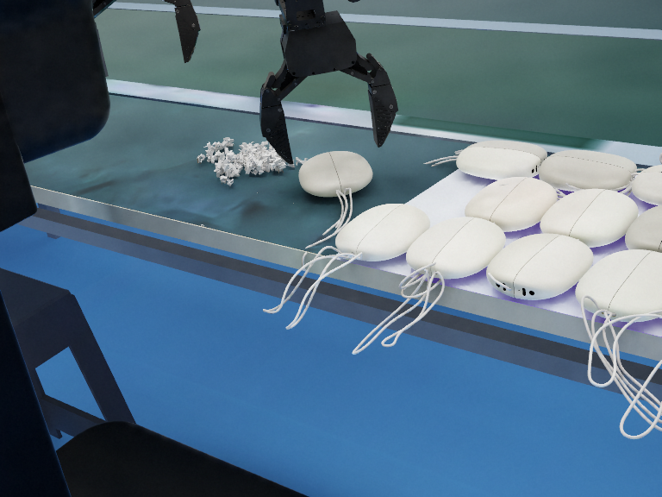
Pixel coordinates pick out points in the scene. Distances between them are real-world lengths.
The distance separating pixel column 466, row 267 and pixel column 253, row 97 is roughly 2 feet.
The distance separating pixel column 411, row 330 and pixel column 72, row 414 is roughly 2 feet.
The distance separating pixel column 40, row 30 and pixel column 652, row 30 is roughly 3 feet.
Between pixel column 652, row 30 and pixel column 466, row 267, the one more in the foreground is pixel column 466, row 267.
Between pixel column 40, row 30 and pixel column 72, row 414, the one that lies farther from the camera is pixel column 72, row 414.
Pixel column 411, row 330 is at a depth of 6 feet.
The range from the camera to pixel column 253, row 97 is 5 feet.
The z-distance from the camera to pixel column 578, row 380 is 5 feet.
